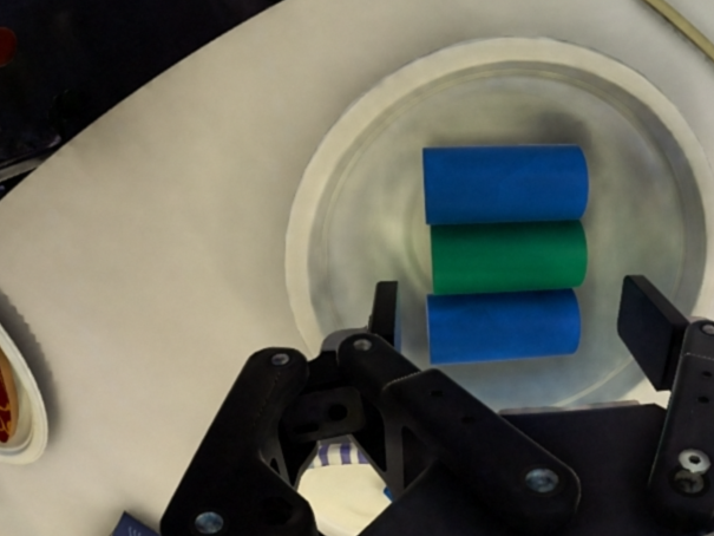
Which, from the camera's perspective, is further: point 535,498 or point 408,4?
point 408,4

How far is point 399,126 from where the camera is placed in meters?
0.175

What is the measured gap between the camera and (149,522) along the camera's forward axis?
1.085ft

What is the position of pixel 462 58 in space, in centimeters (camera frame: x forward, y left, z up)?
(13.6, -2.9, 6.0)

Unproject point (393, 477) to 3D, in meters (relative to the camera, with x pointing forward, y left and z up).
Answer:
(0.102, -0.007, -0.044)

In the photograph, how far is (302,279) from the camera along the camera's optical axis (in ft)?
0.556

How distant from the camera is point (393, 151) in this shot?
191 mm

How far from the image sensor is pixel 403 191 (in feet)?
0.675

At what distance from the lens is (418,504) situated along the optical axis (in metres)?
0.073

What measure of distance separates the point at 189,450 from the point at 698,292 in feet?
0.931

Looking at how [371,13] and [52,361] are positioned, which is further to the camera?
[52,361]

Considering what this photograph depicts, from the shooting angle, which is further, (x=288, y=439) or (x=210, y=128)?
(x=210, y=128)

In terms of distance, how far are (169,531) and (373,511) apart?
25.5 cm

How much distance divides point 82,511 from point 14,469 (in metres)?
0.067

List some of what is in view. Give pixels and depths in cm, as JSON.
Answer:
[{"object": "blue block", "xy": [542, 193], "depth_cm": 17.2}]

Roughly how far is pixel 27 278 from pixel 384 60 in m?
0.230

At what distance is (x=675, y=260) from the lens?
166mm

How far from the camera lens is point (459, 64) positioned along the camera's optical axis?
0.137m
